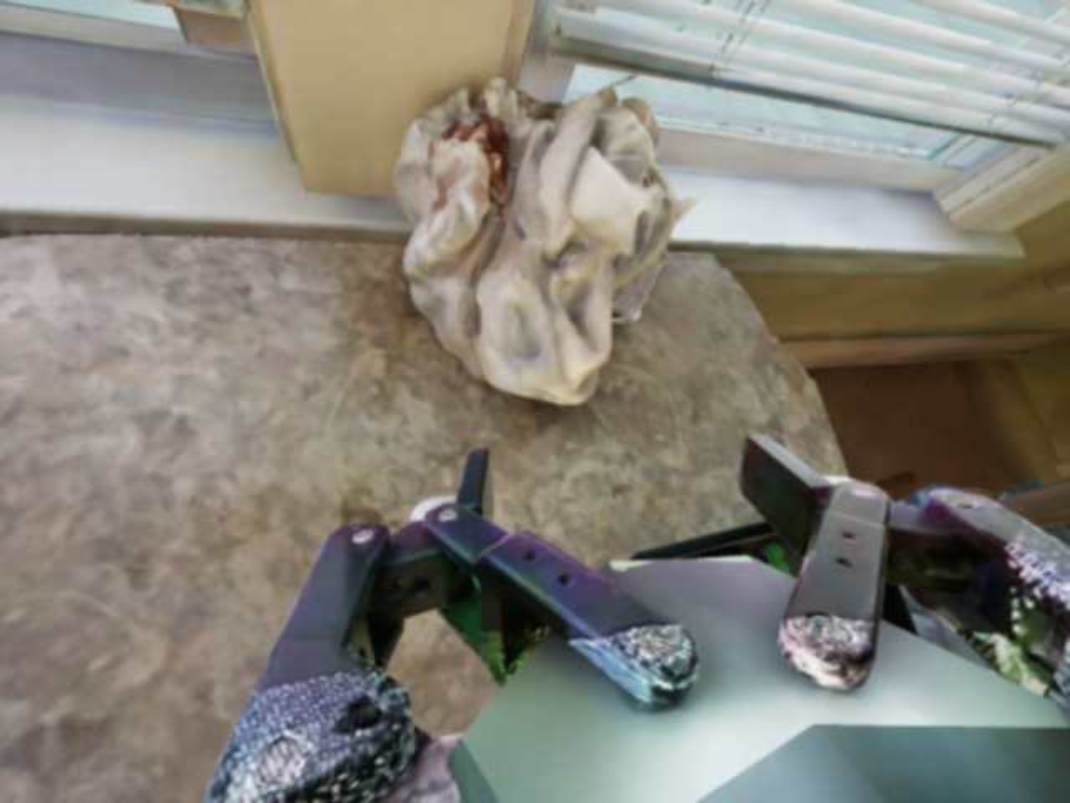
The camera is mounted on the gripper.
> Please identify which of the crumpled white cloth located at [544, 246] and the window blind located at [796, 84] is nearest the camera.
The crumpled white cloth, I think.
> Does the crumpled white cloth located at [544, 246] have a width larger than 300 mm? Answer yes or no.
no
